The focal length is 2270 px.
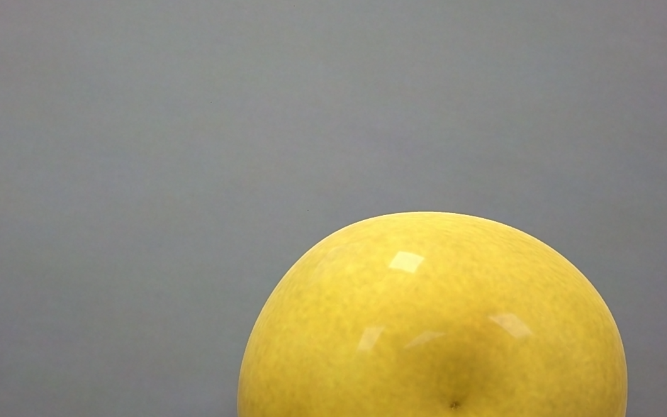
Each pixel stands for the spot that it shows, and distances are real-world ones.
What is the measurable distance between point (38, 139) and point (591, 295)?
24.2cm

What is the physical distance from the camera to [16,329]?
0.531 m

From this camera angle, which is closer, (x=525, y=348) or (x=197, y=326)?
(x=525, y=348)

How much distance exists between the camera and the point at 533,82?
700 millimetres

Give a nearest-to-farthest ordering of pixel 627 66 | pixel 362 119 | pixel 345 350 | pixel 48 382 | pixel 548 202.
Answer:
pixel 345 350 → pixel 48 382 → pixel 548 202 → pixel 362 119 → pixel 627 66

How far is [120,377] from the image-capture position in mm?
513

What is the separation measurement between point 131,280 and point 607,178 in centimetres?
15.1

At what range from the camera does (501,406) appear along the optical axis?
413 mm

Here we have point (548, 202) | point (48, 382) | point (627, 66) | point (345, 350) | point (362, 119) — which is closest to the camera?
point (345, 350)

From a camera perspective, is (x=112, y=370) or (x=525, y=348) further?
(x=112, y=370)

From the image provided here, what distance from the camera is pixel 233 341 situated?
0.533 meters

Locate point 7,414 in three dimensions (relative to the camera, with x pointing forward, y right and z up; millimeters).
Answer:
(495, -71, -45)

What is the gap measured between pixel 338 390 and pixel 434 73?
0.303m

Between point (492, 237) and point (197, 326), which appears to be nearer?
point (492, 237)

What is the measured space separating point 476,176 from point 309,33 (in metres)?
0.117

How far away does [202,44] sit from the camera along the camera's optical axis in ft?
2.334

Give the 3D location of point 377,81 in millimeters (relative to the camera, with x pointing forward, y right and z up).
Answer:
(692, 13, 39)

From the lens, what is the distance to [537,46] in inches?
28.74

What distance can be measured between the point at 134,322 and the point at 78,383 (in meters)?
0.033

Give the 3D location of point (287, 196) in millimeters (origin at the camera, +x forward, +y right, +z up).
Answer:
(610, -12, 3)

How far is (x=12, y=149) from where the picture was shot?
2.055 feet

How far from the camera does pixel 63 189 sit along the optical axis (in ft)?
1.983
